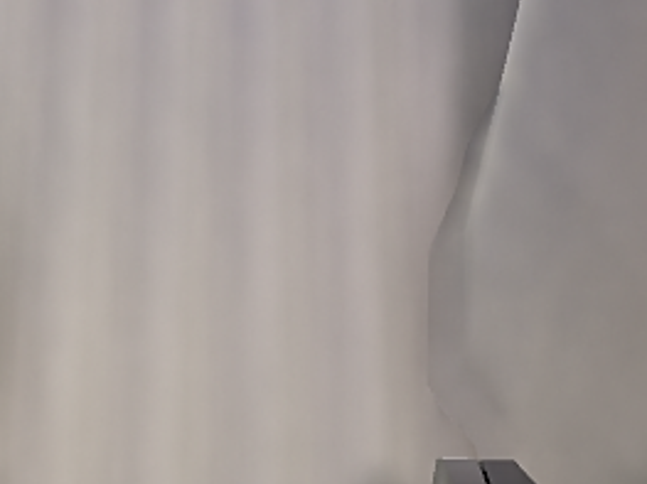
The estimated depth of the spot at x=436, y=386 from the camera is 117mm.
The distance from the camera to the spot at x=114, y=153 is 125mm.
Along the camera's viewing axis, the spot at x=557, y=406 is 107mm out.
